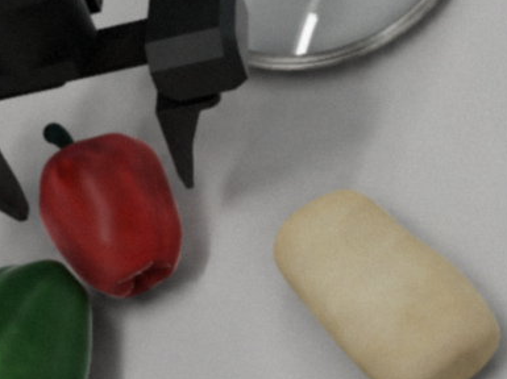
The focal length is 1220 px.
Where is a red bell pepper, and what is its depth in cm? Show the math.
Location: (112, 184)
Edge pixels: (104, 293), (117, 133)
Size in pixels = √((117 - 104)² + (293 - 133)²) = 161 px
Actual size ≈ 7.9 cm
Distance from the camera = focal length × actual size / size in pixels = 1220 × 7.9 / 161 = 59.9 cm
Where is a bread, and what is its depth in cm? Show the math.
Location: (403, 338)
Edge pixels: (298, 209), (468, 378)
Size in pixels = √((468 - 298)² + (378 - 209)²) = 240 px
Actual size ≈ 10.9 cm
Distance from the camera = focal length × actual size / size in pixels = 1220 × 10.9 / 240 = 55.4 cm
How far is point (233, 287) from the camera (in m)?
0.602
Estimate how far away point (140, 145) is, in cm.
60.7
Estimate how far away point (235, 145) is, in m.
0.644
